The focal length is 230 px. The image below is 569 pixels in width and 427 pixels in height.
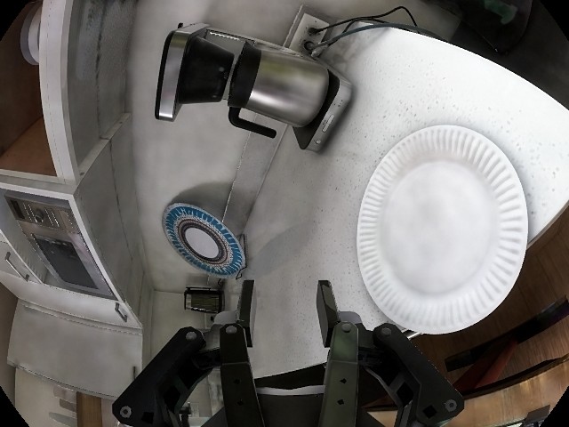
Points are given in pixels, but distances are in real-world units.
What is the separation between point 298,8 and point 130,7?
431 millimetres

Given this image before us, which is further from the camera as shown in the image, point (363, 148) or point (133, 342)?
point (133, 342)

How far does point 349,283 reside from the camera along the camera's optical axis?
33.4 centimetres

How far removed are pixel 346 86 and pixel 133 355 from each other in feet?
4.638

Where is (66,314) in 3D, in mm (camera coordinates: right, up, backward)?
(-1232, -569, -779)

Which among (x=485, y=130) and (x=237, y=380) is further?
(x=485, y=130)

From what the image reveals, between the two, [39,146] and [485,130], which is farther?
[39,146]

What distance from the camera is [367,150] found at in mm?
334

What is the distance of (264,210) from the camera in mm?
783

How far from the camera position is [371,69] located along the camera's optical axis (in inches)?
13.04

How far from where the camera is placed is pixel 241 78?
34.4cm

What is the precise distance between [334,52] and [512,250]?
0.544m

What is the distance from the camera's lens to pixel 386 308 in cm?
23.9

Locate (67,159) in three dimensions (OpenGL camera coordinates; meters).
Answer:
(-0.400, 0.099, -0.278)

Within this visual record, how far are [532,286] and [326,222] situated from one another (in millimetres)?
971

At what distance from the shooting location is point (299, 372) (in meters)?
0.874

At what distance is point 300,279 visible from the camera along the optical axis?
0.480m

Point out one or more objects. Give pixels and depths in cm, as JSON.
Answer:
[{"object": "white paper plate", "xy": [434, 223], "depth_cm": 21.3}, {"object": "kitchen cabinet", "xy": [34, 278], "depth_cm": 49.5}, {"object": "steel coffee carafe", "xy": [259, 71], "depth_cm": 34.7}, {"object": "coffee filter basket", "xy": [199, 87], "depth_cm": 34.2}, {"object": "blue patterned round platter", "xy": [198, 240], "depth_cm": 93.3}, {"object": "cabinet door", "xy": [93, 361], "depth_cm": 71.3}]
